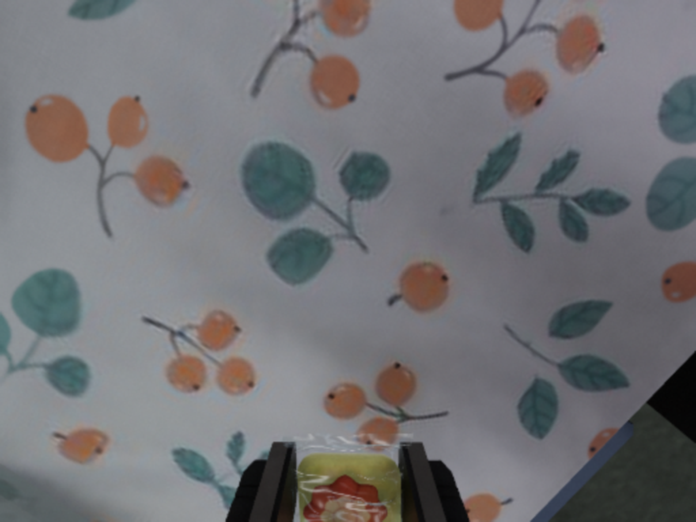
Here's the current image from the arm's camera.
Say the depth of point (526, 390). (Unit: m) Number only. Answer: 0.226
between point (420, 71) and point (46, 386) which is further from camera Answer: point (46, 386)
Distance from camera to point (76, 68): does it exceed 0.4 m? Answer yes or no. Answer: No
